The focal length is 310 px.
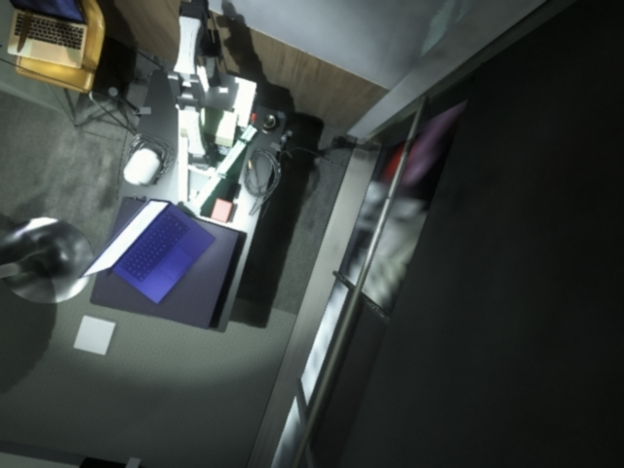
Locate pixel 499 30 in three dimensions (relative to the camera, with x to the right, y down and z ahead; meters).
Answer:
(0.597, -0.647, 0.980)

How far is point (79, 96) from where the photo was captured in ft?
6.99

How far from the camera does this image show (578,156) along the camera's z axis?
2.133ft

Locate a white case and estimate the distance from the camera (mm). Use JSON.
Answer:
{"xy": [144, 175], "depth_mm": 1250}

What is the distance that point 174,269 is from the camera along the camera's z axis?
1.26 m

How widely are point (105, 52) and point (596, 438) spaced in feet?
9.68

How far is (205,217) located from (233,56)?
1.03 meters

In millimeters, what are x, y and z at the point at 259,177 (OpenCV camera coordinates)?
(-241, -259, 1424)

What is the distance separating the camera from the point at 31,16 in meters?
1.42

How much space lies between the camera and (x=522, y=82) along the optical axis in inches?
35.34

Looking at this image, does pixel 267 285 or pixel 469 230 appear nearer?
pixel 469 230

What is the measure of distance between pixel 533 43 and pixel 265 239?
1908mm

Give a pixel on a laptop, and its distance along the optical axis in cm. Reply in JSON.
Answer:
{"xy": [63, 34], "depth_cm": 144.0}

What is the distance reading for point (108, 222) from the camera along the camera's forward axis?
7.289ft

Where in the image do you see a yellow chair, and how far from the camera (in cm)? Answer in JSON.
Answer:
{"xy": [84, 82], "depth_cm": 146.5}

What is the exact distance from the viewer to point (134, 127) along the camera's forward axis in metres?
2.20

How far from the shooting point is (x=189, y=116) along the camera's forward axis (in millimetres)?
1069

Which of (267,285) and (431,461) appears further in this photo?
(267,285)

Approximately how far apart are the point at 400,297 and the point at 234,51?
157.5 cm

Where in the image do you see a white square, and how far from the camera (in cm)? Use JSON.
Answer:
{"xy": [108, 327], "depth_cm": 224.0}

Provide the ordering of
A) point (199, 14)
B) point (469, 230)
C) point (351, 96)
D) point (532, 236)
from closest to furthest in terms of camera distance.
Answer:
point (532, 236) < point (469, 230) < point (199, 14) < point (351, 96)
